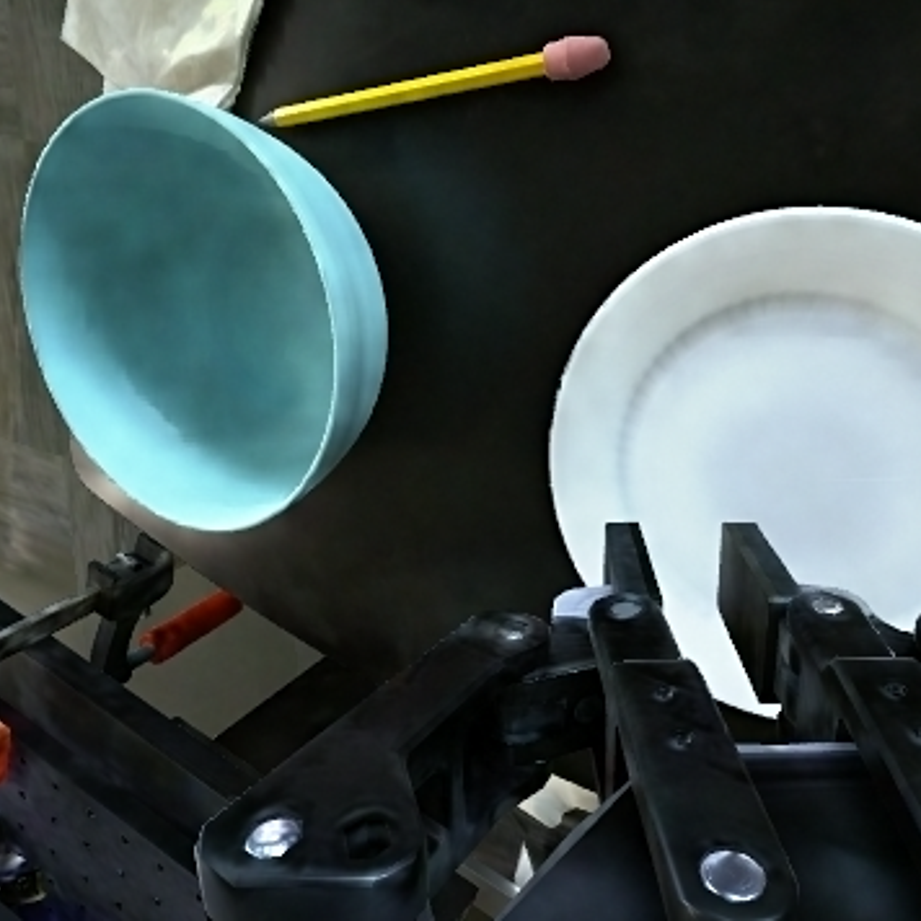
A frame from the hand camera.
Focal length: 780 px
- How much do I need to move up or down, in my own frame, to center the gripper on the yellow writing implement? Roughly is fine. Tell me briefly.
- Roughly 13 centimetres up.
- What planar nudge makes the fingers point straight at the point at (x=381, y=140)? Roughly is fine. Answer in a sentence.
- I'd say 10 centimetres left and 10 centimetres up.
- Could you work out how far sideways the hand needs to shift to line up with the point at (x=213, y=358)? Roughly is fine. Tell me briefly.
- About 19 centimetres left, I think.
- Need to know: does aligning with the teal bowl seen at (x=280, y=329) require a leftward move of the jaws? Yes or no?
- Yes.
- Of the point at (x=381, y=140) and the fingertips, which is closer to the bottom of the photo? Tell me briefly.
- The fingertips are nearer the bottom of the photo than the point at (x=381, y=140).
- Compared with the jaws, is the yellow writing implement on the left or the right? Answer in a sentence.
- I'm going with left.
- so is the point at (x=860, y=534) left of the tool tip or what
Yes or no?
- No.
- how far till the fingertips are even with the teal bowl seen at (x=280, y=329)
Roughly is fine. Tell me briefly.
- 21 centimetres.
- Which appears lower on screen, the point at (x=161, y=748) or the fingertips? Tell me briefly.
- The point at (x=161, y=748) is lower in the picture.
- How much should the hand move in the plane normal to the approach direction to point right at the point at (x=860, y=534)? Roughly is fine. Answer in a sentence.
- Move the gripper 8 centimetres right and 4 centimetres down.
